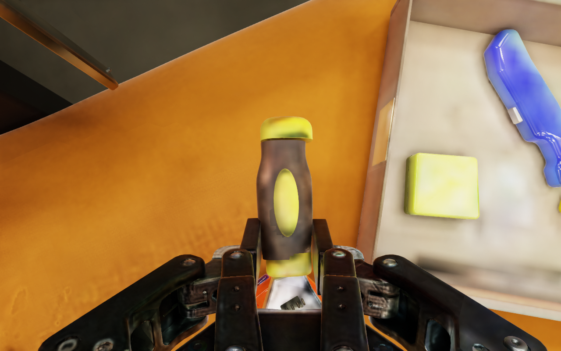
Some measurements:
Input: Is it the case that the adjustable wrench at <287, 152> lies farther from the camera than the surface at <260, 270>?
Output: No.
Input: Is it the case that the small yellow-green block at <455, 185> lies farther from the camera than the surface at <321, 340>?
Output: Yes.
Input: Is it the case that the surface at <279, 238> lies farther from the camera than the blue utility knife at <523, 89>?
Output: No.
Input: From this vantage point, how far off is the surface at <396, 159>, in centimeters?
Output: Maybe 30.8 centimeters.
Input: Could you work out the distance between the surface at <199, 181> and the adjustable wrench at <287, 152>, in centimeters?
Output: I'd say 15.5 centimeters.
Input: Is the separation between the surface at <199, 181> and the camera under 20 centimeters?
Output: No.
